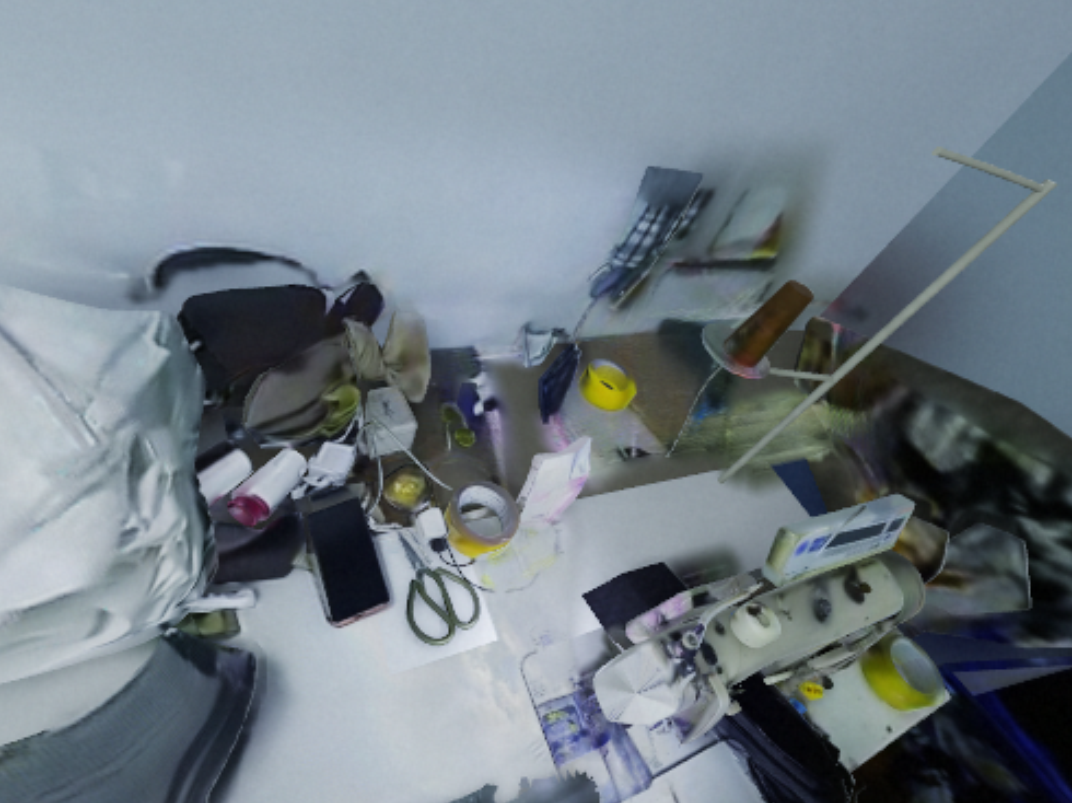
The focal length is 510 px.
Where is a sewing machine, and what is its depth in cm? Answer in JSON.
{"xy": [841, 563], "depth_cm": 65.7}
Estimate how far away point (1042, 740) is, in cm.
107.1
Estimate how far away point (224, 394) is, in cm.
72.5
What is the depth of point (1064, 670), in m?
1.029
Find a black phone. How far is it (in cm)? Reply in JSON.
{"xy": [346, 561], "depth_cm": 68.3}
